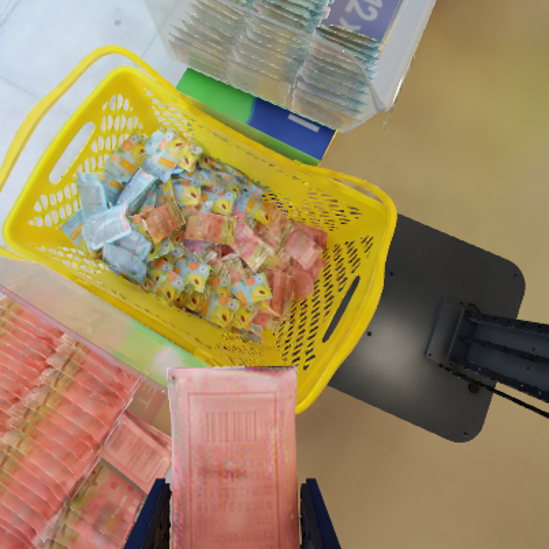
Q: Quick one: depth of the flat pink packet at column 234, row 409? Measure in cm.
A: 13.6 cm
Q: Quick one: depth of the yellow plastic basket at column 361, row 307? Measure in cm.
A: 46.2 cm
Q: Quick one: depth of pixel column 258, row 178? Measure in cm.
A: 56.9 cm
Q: Quick one: depth of pixel column 235, row 373? Measure in cm.
A: 13.6 cm
Q: Quick one: depth of pixel column 351, row 152? Measure in cm.
A: 136.5 cm
Q: Quick one: depth of pixel column 146, row 314? Measure in cm.
A: 45.1 cm
Q: distance camera pixel column 482, row 455
Measure in cm.
A: 142.7 cm
